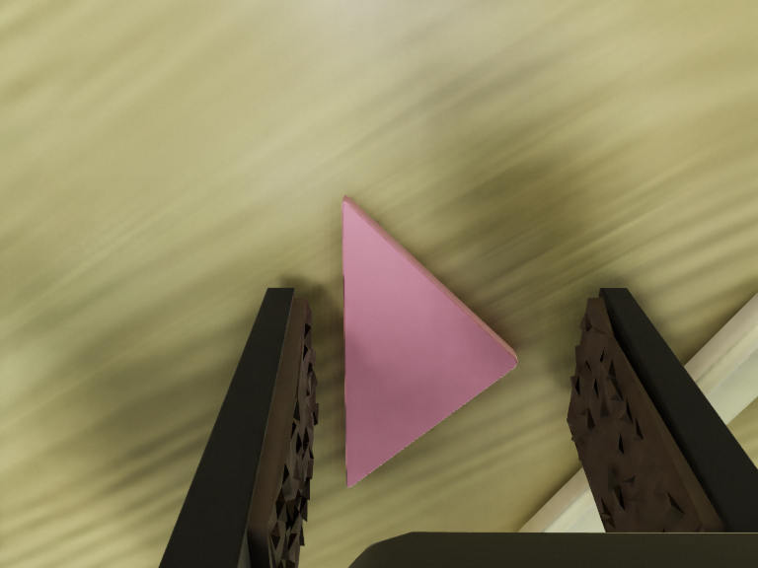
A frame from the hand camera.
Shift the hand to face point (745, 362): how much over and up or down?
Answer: 51 mm to the right / 4 mm down
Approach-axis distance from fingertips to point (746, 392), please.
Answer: approximately 5 mm
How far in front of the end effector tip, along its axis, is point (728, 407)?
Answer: approximately 5 mm
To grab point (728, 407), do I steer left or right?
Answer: right
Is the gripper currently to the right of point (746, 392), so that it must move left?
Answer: no
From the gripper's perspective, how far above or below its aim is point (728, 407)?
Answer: 14 mm down
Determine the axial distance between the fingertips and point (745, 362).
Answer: approximately 5 mm
